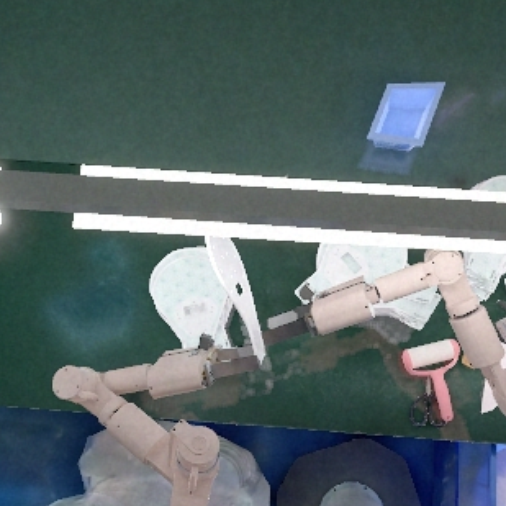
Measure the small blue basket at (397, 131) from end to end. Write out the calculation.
True size ≈ 16.6 cm
Edge pixels: (392, 148), (415, 83)
Size in pixels = √((415 − 392)² + (148 − 83)²) = 69 px
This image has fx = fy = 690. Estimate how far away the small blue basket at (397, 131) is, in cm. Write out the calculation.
Distance from the camera = focal length × true size / size in pixels = 690 × 16.6 / 69 = 166.0 cm
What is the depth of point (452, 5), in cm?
184.9
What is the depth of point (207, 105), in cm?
179.1
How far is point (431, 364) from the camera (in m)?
1.620
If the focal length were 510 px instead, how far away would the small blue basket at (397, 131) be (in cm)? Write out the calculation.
Distance from the camera = focal length × true size / size in pixels = 510 × 16.6 / 69 = 122.7 cm
